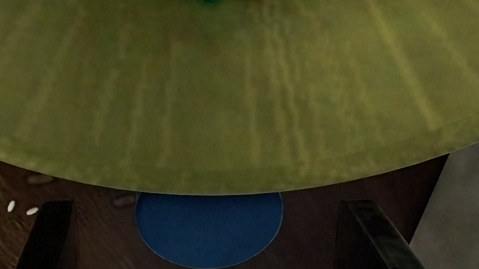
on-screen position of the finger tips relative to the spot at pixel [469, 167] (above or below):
Below.
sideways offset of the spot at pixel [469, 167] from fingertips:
Right: 7.9 cm.
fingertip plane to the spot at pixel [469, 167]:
4.4 cm.
